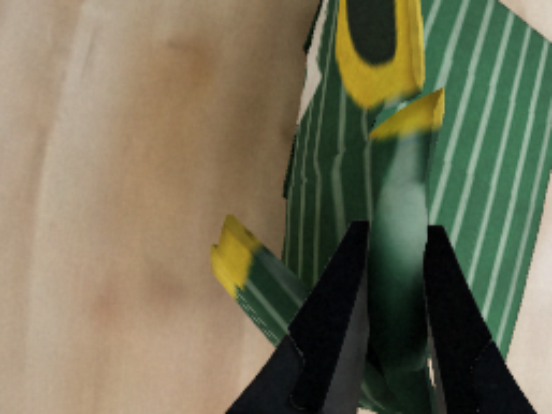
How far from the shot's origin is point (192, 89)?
343 millimetres

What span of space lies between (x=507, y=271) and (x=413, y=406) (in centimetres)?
35.2

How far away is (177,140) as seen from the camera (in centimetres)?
34.2

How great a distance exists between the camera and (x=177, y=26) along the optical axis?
0.33 metres

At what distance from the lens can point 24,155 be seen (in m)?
0.31

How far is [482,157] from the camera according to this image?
1.430 feet

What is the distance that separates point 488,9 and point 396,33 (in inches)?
12.68

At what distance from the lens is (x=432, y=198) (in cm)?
41.8

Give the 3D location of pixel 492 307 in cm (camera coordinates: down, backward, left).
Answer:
(8.8, -45.3, -17.4)

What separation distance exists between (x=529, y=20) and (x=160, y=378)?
1.360 feet

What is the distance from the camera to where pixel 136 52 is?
0.33 meters

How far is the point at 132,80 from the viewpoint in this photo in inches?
12.88

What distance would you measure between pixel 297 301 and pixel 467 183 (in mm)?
303

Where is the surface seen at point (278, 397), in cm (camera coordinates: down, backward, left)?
(3.2, -9.6, 0.1)

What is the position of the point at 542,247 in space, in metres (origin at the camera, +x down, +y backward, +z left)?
(0.042, -0.482, -0.235)

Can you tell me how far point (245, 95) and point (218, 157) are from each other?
0.04 metres

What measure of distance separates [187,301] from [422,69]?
0.817 ft

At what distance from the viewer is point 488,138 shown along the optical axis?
1.435ft

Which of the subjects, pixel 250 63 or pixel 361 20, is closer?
pixel 361 20
